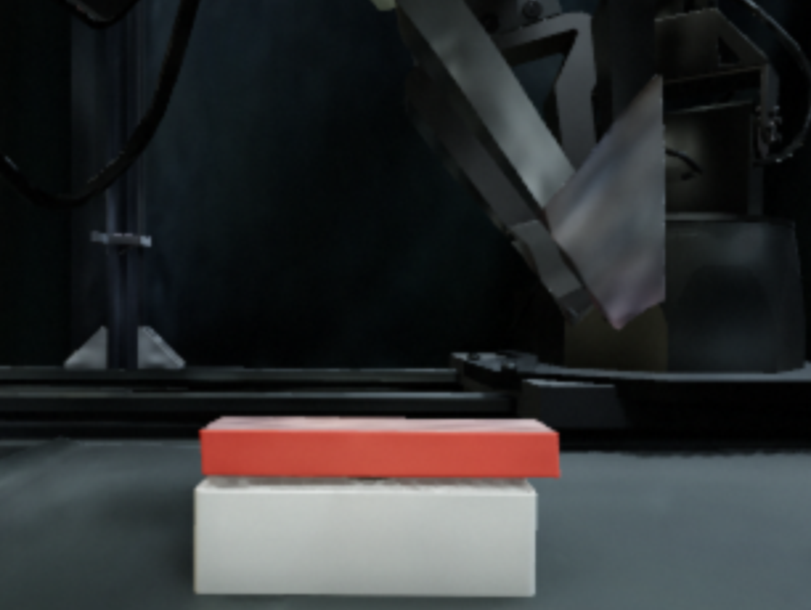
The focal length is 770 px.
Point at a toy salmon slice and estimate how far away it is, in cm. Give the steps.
Position in the image: (258, 457)
Endpoints: (201, 446), (559, 446)
Size in pixels = 559 - 201 = 358 px
Actual size: about 7.4 cm
Depth = focal length * actual size / size in pixels = 770 * 7.4 / 358 = 15.9 cm
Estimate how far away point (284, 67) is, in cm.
53.3
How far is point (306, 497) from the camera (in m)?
0.156
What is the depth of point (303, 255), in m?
0.546
